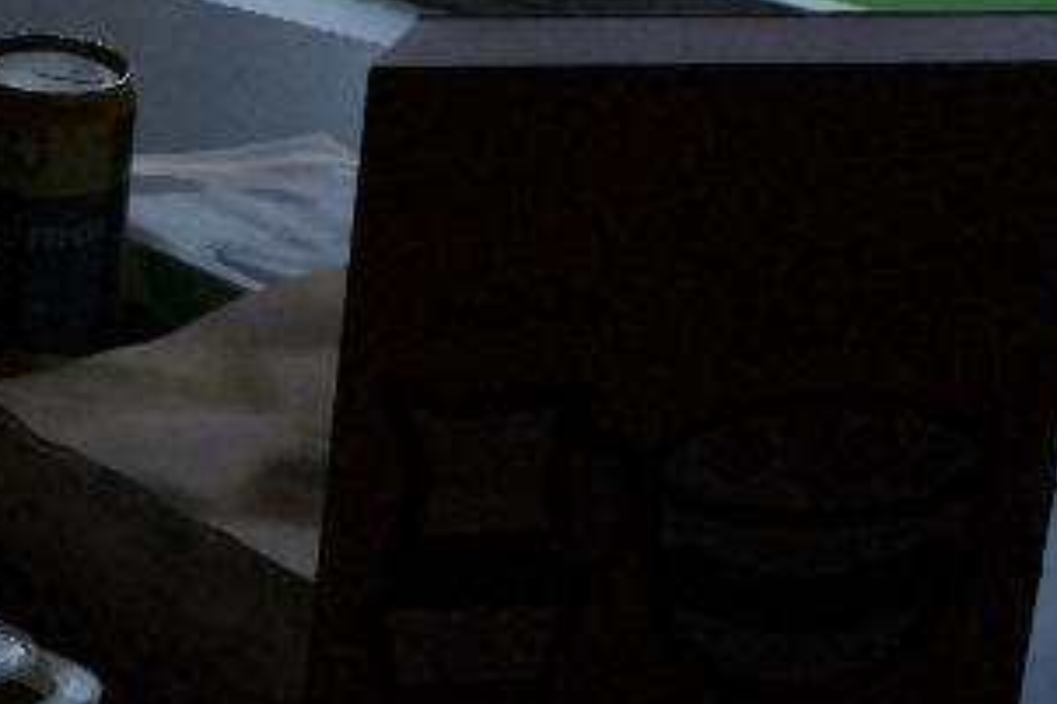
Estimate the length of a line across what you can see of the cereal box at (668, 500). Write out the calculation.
Actual size ≈ 19.4 cm
Opposite edges: (329, 465), (1045, 539)
Size in pixels = sqrt((1045 - 329)^2 + (539 - 465)^2) = 720 px
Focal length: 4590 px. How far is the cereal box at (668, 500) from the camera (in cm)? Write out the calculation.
Distance = focal length * actual size / size in pixels = 4590 * 19.4 / 720 = 123.7 cm
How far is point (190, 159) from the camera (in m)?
1.764
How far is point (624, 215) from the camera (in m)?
1.139
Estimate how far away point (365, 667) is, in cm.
117.4
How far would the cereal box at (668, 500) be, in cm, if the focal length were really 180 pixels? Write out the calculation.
Distance = focal length * actual size / size in pixels = 180 * 19.4 / 720 = 4.8 cm
